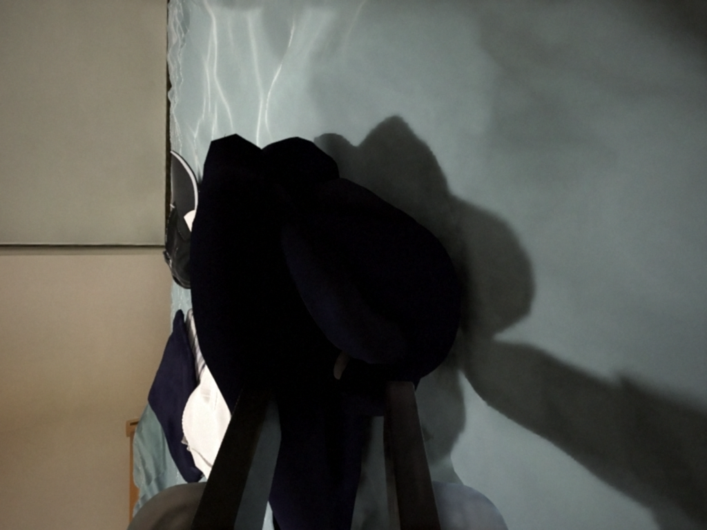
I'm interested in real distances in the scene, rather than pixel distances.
Question: What is the distance between the spot at pixel 63,89 and the spot at pixel 99,93, measured point to point? Say it as you would aloud.
Answer: one hundred fourteen millimetres

Question: What is the distance between the spot at pixel 430,289 and the spot at pixel 532,243, measured point to point? Say it as you would aloud.
Answer: twenty-eight millimetres

Question: What is the distance between the spot at pixel 576,153 and the spot at pixel 342,242, measured point to point? Say it as you would aloud.
Answer: sixty-one millimetres

Question: Please tell me the depth of the spot at pixel 423,174 as seen from the camera. Say it as you would aloud.
Answer: one hundred twenty-two millimetres

